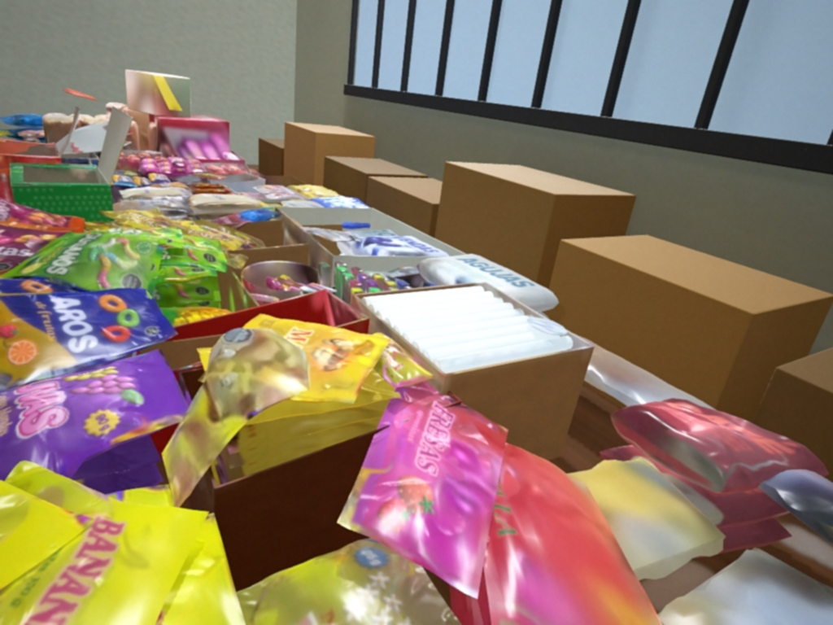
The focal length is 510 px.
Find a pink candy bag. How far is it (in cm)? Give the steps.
Pixel: (431, 477)
Edge pixels: (367, 454), (493, 507)
Size in pixels = sqrt((493 - 367)^2 + (507 - 454)^2) = 137 px
Actual size ≈ 8.8 cm
Distance = focal length * actual size / size in pixels = 510 * 8.8 / 137 = 32.8 cm
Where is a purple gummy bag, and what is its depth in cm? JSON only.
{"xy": [94, 425], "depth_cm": 32.0}
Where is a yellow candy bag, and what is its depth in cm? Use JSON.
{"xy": [337, 361], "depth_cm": 38.5}
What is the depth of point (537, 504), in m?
0.309
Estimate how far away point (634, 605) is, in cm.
26.4
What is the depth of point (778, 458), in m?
0.399
